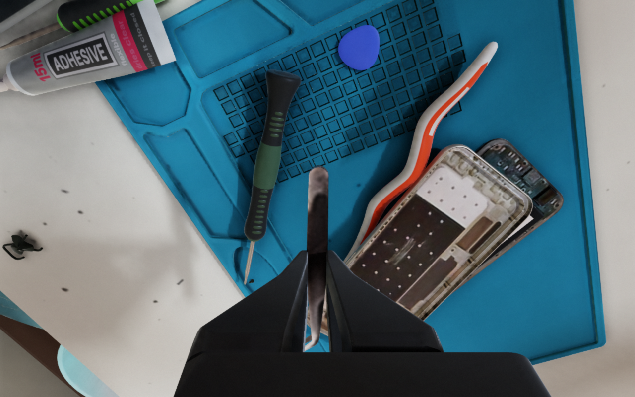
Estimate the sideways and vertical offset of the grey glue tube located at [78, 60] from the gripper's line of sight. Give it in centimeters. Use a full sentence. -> Aligning the claw with the grey glue tube located at [78, 60] in the tool frame takes 11.2 cm to the left and 7.6 cm up.
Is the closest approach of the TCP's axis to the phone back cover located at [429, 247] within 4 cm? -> no
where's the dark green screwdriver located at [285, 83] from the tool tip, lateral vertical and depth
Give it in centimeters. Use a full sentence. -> Relative to the gripper's fingertips, the dark green screwdriver located at [285, 83] is positioned 1.5 cm to the left, 6.6 cm up and 5.3 cm forward.
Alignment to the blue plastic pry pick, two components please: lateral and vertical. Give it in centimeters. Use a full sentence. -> For a straight-on approach to the blue plastic pry pick, shift the end effector 2.1 cm to the right and 8.1 cm up.
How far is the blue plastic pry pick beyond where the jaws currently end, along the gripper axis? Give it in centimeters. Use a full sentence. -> For the fingertips to be even with the blue plastic pry pick, the arm must advance 6.8 cm.
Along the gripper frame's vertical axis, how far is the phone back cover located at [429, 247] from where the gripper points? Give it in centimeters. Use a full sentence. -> In gripper coordinates, the vertical correction needed to align with the phone back cover located at [429, 247] is 3.3 cm down.
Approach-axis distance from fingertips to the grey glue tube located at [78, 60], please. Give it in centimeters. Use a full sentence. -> In the pointing direction, the distance still to close between the jaws and the grey glue tube located at [78, 60] is 5.4 cm.
